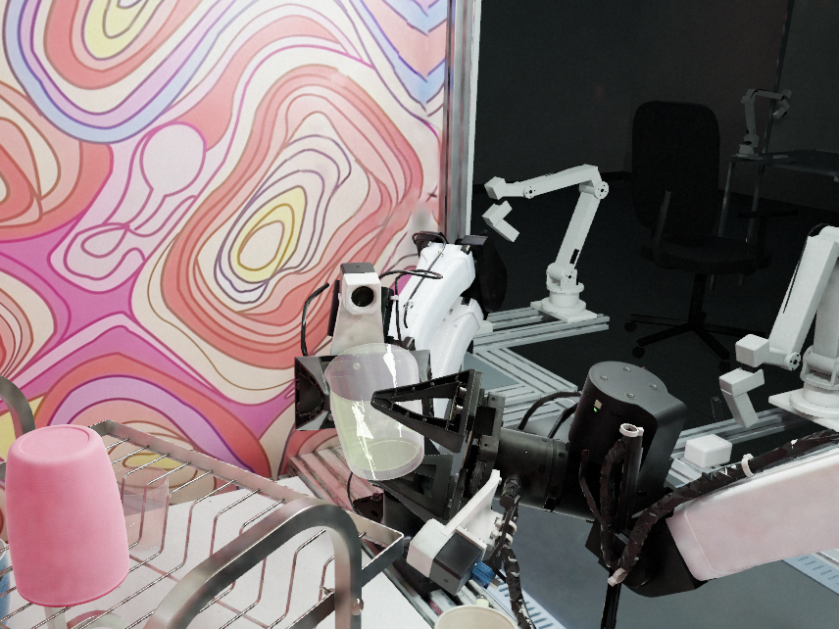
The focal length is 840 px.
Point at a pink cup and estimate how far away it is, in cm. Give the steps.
Pixel: (85, 508)
Edge pixels: (51, 426), (77, 605)
Apparent span = √((77 - 51)² + (605 - 426)²) = 181 px
Physical span ≈ 11.9 cm
Depth = focal length · physical span / apparent span = 840 · 11.9 / 181 = 55.2 cm
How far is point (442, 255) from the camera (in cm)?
103.2
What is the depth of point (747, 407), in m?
1.248
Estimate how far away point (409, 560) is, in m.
0.634
